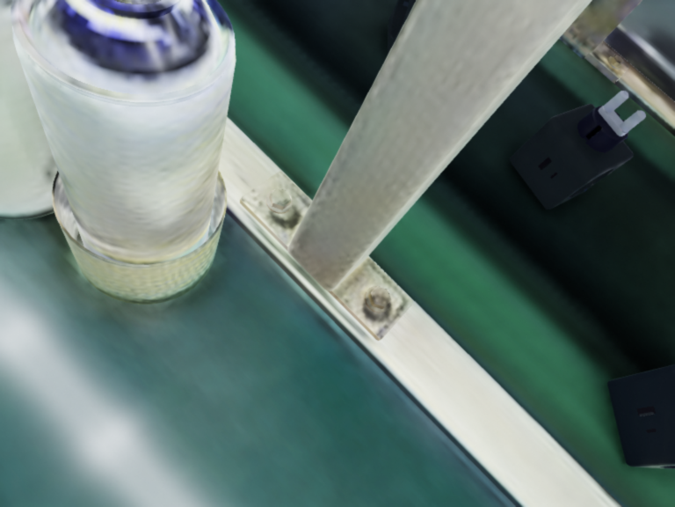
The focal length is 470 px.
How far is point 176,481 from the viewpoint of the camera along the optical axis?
0.759 ft

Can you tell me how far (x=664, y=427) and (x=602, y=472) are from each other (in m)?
0.05

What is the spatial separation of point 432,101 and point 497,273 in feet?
0.72

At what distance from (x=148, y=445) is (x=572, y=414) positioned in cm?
27.0

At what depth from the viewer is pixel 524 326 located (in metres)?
0.34

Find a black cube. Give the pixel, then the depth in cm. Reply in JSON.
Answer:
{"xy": [582, 133], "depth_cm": 36.0}

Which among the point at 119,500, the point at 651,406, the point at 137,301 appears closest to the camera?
the point at 119,500

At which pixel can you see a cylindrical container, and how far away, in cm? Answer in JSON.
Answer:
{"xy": [166, 109], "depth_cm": 14.1}

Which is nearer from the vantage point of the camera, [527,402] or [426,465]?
[426,465]

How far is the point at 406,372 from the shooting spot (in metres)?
0.29

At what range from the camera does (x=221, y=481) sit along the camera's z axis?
237mm

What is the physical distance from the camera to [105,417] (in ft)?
0.77

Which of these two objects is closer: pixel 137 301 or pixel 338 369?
pixel 137 301

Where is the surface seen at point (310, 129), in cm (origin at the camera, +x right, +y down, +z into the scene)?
(-2.0, -9.4, 35.5)

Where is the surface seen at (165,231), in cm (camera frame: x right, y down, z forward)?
(-7.5, -1.0, 20.4)

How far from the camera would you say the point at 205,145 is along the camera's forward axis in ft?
0.55

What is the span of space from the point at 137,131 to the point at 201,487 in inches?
7.05

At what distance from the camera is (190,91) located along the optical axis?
14.1cm

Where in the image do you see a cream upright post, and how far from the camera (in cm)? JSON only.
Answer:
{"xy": [404, 102], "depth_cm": 17.0}

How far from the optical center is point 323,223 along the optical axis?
24.9 cm
